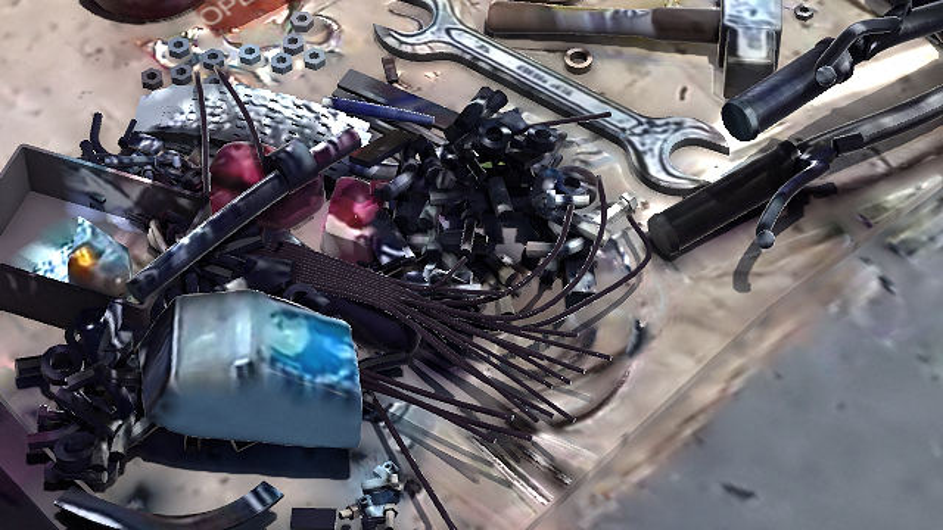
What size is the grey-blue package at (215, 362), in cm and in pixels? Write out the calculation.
Actual size ≈ 15.4 cm
Endpoints: (138, 355), (359, 375)
Size in the image = √((359 - 138)² + (375 - 355)²) = 222 px
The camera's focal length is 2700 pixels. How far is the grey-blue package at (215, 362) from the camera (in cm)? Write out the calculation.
Depth = focal length × actual size / size in the image = 2700 × 15.4 / 222 = 187.3 cm
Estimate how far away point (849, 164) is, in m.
2.046
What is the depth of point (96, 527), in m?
1.836
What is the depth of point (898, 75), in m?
2.108
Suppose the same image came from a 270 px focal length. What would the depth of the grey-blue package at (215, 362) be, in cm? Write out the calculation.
Depth = focal length × actual size / size in the image = 270 × 15.4 / 222 = 18.7 cm
